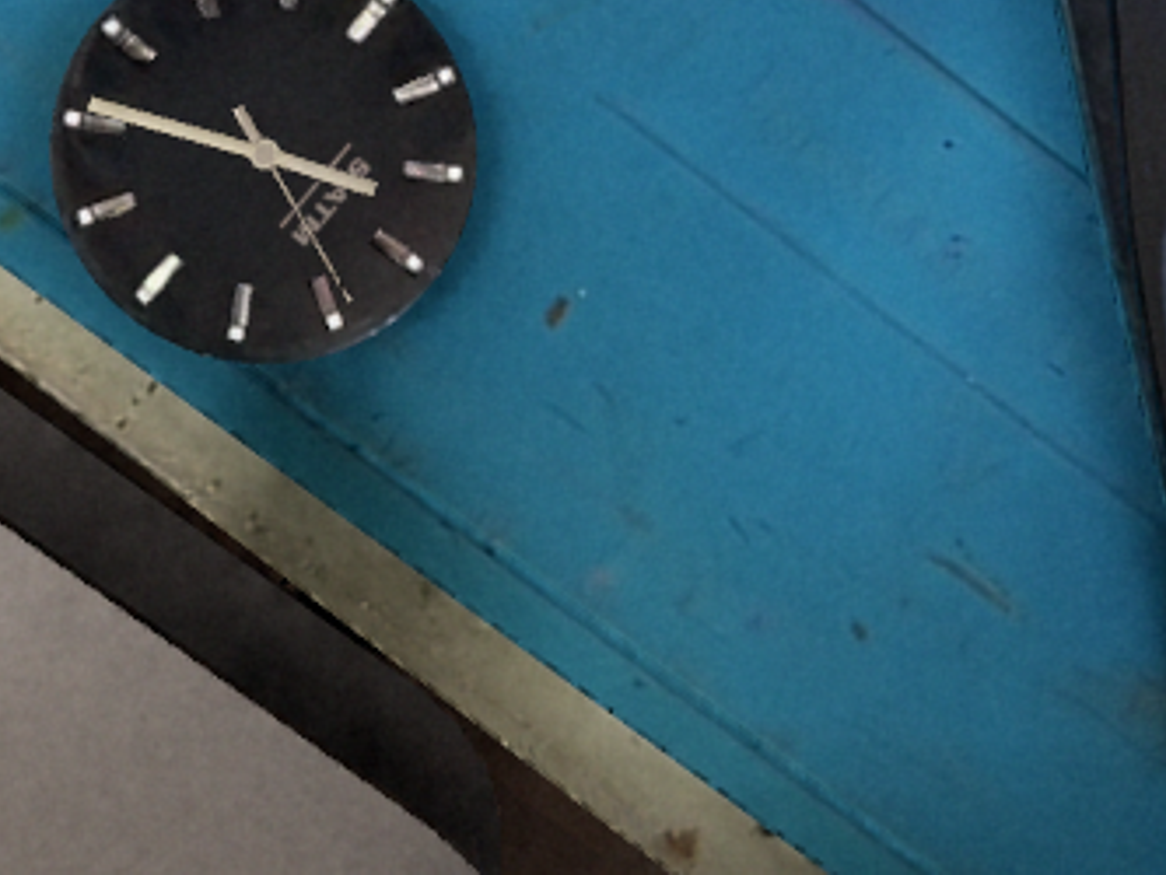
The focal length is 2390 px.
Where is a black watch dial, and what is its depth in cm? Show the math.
Location: (267, 194)
Edges: (49, 152), (476, 152)
Size in the image = 476 - 49 = 427 px
Physical size ≈ 3.4 cm
Depth = focal length * physical size / size in the image = 2390 * 3.4 / 427 = 19.0 cm
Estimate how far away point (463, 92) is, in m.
0.191
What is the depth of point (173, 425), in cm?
19.8
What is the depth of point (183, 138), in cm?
18.9
